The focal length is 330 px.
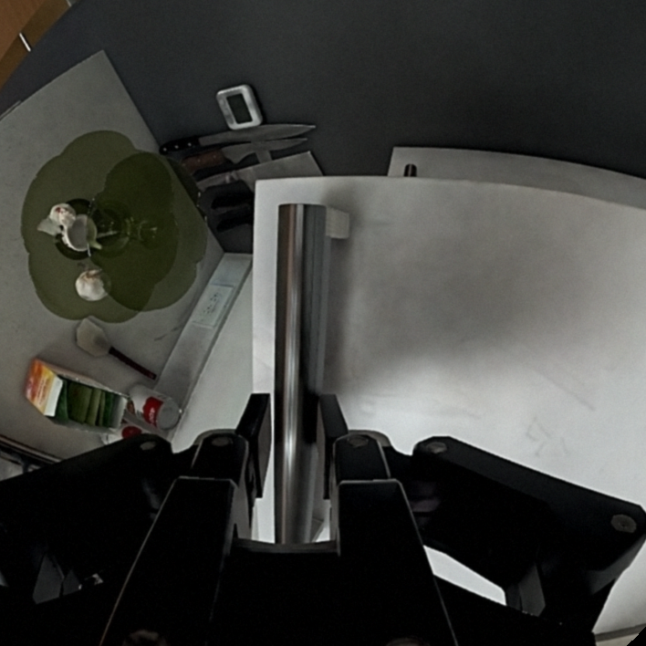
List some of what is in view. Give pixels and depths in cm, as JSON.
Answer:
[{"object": "knife", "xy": [224, 153], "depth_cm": 56.2}, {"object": "kitchen utensil", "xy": [93, 335], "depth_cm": 51.6}, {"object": "green glass cake stand", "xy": [132, 242], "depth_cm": 34.9}]

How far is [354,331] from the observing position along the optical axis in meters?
0.13

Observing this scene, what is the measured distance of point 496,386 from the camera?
0.381 feet

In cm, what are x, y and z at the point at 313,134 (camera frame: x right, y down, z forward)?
(-1.2, -31.9, 49.2)

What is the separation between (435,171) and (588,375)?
0.39m

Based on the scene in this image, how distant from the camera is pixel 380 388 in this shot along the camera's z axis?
134mm

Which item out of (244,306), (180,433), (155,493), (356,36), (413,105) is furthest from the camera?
(244,306)

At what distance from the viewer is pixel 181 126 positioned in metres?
0.53

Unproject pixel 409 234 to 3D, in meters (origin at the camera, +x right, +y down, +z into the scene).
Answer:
(0.032, -0.033, 0.116)

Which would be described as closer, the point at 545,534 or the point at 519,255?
the point at 545,534

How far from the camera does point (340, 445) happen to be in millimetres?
76

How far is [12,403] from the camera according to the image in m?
0.36

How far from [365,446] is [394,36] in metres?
0.48

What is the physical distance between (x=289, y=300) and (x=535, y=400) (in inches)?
4.10

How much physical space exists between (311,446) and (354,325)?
5.1cm

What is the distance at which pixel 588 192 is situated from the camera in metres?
0.33

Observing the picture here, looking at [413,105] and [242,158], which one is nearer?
[413,105]

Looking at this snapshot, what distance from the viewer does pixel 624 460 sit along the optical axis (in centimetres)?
9.8
